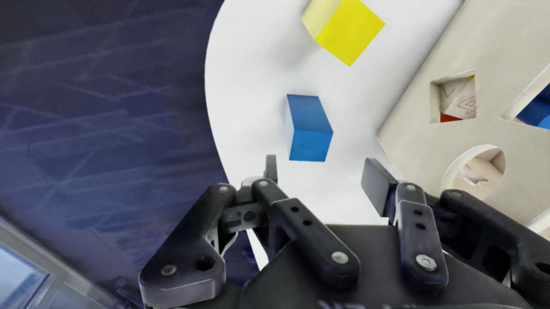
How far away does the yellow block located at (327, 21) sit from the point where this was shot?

approx. 13.8 centimetres

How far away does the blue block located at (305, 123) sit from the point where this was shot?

approx. 19.1 centimetres

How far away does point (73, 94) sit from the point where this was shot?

approx. 99.5 centimetres

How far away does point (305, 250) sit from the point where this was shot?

approx. 8.0 centimetres

